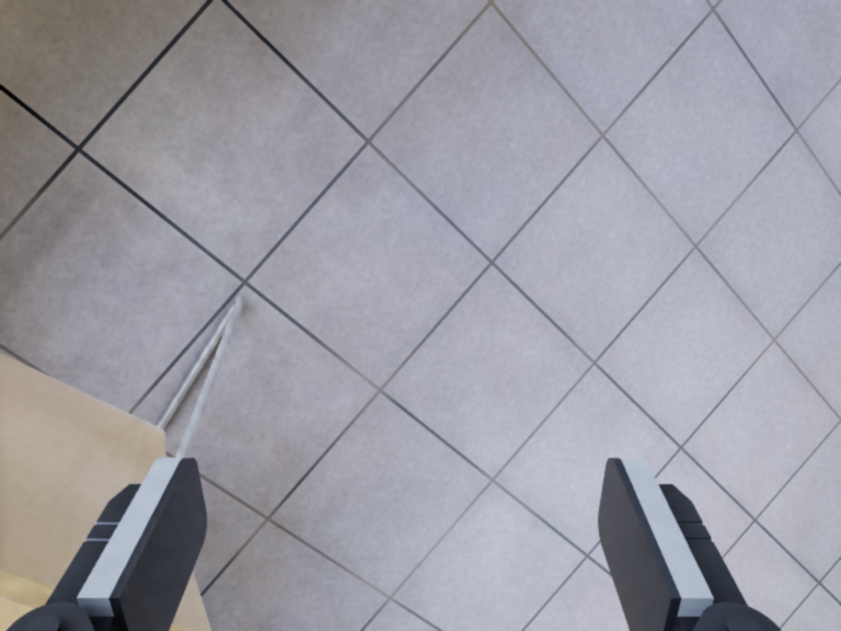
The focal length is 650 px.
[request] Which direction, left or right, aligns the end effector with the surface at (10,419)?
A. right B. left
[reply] B
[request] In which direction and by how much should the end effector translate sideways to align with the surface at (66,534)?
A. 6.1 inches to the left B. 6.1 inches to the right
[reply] A
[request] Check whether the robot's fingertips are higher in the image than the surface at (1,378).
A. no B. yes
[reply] A
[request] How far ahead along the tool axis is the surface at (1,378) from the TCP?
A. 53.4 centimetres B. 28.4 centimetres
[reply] B
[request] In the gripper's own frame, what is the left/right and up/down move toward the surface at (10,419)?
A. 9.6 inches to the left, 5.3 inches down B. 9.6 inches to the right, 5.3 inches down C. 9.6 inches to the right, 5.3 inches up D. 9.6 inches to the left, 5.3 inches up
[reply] A
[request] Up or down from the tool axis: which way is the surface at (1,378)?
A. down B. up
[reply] A
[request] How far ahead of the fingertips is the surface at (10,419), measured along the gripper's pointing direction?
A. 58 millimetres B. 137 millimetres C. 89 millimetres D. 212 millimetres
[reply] D
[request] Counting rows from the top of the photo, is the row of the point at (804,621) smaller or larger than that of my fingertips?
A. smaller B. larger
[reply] B
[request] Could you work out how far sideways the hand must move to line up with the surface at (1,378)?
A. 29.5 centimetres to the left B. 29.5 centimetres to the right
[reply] A
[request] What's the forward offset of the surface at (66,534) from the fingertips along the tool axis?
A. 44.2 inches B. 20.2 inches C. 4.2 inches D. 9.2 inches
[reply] C
